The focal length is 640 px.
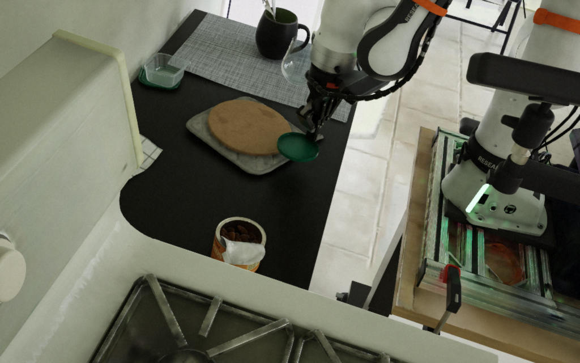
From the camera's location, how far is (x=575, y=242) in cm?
123.7

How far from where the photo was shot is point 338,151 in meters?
1.41

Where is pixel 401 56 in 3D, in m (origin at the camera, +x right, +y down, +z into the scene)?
(0.183, -0.205, 1.053)

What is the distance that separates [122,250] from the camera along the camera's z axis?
0.83 m

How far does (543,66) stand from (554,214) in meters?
0.79

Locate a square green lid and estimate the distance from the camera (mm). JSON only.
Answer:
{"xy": [143, 77], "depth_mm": 1457}

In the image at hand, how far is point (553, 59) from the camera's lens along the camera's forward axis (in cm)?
101.7

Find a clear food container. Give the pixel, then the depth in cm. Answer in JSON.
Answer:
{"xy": [174, 66], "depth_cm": 148.5}

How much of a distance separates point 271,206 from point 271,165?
0.12 metres

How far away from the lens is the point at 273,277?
109.3 centimetres

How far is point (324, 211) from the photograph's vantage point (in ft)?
4.11

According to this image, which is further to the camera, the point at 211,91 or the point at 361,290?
the point at 361,290

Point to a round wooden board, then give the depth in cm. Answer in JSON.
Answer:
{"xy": [260, 130], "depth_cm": 137.0}

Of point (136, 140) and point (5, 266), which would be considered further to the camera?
point (136, 140)

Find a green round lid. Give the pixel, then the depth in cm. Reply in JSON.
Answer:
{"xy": [293, 147], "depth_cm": 130.9}

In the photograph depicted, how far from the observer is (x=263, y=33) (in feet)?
5.23

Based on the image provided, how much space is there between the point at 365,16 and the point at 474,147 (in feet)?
1.09

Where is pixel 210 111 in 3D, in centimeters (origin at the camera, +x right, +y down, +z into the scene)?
(-17.0, -15.0, 137.4)

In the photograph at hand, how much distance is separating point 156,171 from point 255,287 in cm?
47.2

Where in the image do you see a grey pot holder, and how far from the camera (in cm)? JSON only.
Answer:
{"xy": [265, 161], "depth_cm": 130.9}

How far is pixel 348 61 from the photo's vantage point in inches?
46.44

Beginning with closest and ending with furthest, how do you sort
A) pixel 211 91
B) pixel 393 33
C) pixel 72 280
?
pixel 72 280, pixel 393 33, pixel 211 91
